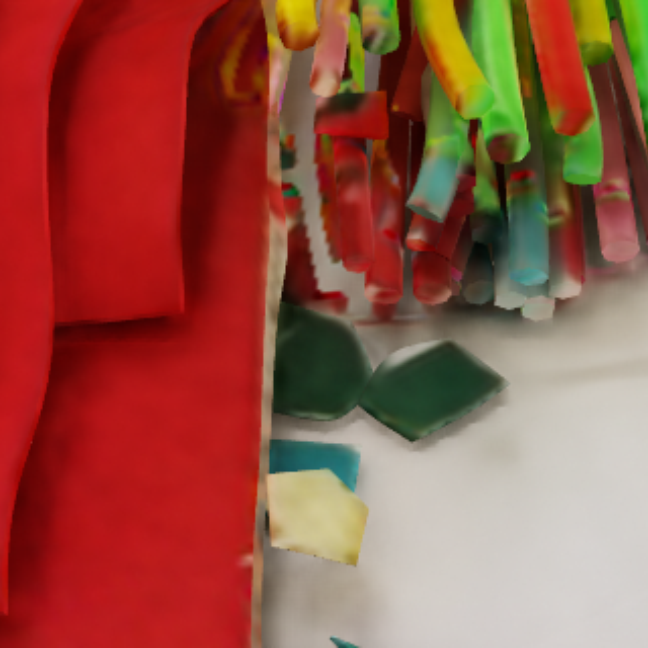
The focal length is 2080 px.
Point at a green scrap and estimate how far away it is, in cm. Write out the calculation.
Location: (466, 383)
Endpoints: (370, 416), (477, 357)
Apparent size = √((477 - 370)² + (416 - 357)²) = 122 px
Actual size ≈ 2.1 cm
Distance = focal length × actual size / apparent size = 2080 × 2.1 / 122 = 35.8 cm
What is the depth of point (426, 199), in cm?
34.7
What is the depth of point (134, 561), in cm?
32.8
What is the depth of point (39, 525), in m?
0.337
